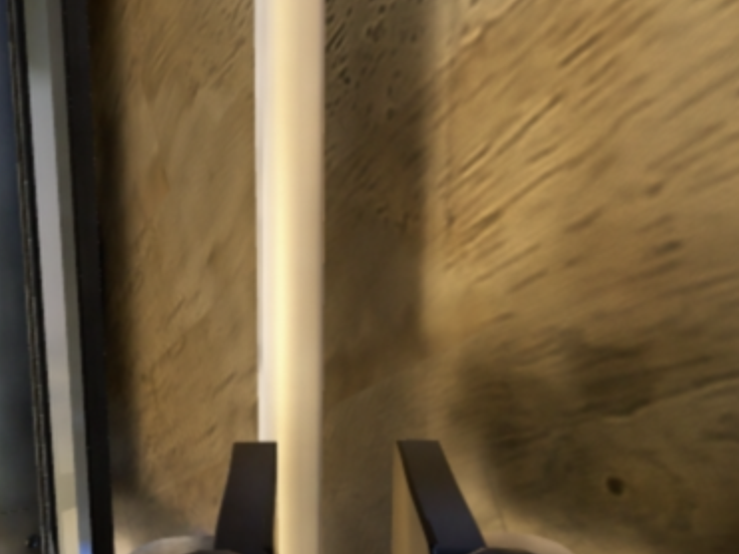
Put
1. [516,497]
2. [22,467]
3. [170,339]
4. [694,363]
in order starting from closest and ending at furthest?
[694,363] < [516,497] < [170,339] < [22,467]

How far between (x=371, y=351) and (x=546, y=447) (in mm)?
47

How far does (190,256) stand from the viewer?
0.24 m

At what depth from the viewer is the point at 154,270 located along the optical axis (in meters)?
0.27

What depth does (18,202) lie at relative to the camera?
0.948ft

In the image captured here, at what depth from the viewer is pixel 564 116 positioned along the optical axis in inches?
4.99

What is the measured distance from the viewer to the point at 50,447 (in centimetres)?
28.8

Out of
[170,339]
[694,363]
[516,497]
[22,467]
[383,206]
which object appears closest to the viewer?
[694,363]

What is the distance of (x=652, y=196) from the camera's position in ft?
0.38

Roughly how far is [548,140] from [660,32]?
2.3 cm

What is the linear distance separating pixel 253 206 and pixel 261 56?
7.3cm

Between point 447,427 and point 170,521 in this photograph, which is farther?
point 170,521

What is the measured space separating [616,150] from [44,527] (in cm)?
26.1

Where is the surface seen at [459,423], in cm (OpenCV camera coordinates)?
(1.6, 2.7, 15.4)

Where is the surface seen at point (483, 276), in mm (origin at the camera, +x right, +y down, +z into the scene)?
(19, 0, 144)

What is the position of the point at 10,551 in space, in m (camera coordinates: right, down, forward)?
(-0.140, 0.107, 0.311)

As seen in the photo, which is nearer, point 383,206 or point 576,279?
point 576,279

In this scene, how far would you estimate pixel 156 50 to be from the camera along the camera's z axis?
0.807ft

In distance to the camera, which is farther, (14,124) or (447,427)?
(14,124)

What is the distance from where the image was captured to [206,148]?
22.6 centimetres

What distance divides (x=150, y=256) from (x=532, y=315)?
0.17 meters

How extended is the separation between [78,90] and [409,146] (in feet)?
0.20

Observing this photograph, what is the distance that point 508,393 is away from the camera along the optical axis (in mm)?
143
